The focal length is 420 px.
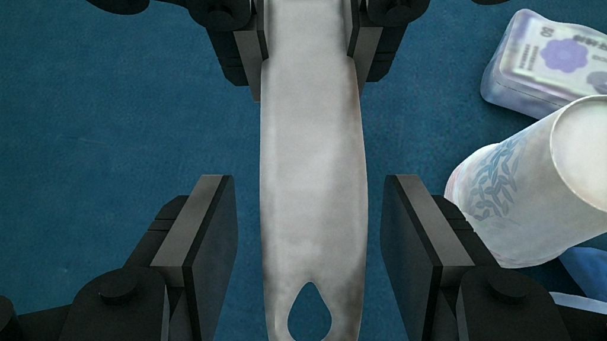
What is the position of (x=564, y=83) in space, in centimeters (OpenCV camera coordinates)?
(15.9, -5.4, 25.4)

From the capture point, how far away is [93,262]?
25.4cm

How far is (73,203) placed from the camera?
26.5 centimetres

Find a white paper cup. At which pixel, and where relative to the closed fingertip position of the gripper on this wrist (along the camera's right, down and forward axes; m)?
[540,234], offset (0.110, 0.018, 0.097)

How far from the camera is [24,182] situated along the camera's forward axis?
0.884 ft

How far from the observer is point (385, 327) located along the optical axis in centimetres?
24.2

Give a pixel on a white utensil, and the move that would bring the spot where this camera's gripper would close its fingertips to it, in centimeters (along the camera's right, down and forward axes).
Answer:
(299,165), offset (-0.2, -1.3, -1.0)

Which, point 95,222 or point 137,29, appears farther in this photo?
point 137,29

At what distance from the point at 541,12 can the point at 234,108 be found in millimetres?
236

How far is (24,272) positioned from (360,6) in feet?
0.862

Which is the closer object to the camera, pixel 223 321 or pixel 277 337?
pixel 277 337

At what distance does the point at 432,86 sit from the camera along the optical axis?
0.949 ft

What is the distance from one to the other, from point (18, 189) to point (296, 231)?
261 millimetres

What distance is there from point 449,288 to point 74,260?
0.252 meters

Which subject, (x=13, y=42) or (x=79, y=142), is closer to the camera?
(x=79, y=142)

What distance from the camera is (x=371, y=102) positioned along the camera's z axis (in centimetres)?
28.6

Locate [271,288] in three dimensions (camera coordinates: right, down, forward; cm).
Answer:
(-0.6, 2.2, 7.9)

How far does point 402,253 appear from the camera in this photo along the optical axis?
0.084 meters

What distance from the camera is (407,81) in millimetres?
291
